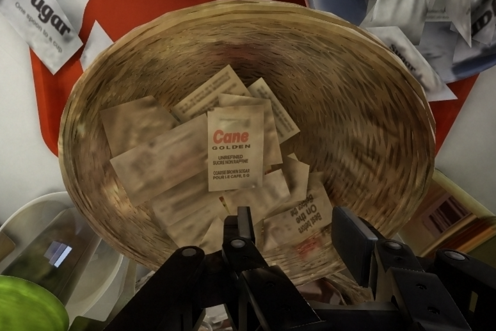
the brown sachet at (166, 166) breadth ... 0.04 metres
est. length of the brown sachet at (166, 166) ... 0.07 metres
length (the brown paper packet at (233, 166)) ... 0.06 metres
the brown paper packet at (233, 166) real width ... 0.04 metres
